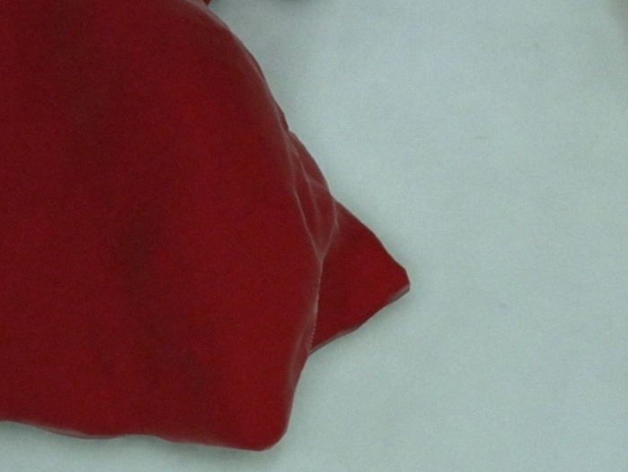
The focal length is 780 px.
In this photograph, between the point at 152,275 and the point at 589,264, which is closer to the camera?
the point at 152,275

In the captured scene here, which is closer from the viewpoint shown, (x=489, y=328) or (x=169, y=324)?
(x=169, y=324)

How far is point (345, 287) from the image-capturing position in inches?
7.58

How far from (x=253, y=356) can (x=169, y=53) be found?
6.3cm

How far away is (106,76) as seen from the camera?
0.162 metres

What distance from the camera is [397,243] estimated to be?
0.216 m

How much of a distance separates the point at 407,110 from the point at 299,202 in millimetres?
95

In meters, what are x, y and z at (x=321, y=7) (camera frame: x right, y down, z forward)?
(0.003, -0.080, 0.276)

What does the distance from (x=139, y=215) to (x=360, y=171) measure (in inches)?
3.64

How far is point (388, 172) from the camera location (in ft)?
0.760

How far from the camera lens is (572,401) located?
192 mm

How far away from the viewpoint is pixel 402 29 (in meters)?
0.272

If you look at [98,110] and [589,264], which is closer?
[98,110]

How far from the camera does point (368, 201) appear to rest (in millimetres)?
224

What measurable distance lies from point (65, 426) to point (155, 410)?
0.072 feet

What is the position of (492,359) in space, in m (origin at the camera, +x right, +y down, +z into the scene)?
(0.044, 0.031, 0.197)

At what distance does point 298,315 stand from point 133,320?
0.110ft

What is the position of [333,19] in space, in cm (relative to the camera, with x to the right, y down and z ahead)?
(0.7, -7.5, 27.3)

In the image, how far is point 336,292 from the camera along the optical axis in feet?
0.626

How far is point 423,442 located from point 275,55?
13.8cm

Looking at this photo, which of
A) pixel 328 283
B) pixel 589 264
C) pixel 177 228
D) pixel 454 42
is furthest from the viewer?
pixel 454 42

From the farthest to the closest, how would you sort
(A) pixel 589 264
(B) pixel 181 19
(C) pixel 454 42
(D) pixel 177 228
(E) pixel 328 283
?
(C) pixel 454 42, (A) pixel 589 264, (E) pixel 328 283, (B) pixel 181 19, (D) pixel 177 228

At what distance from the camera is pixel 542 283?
0.212m
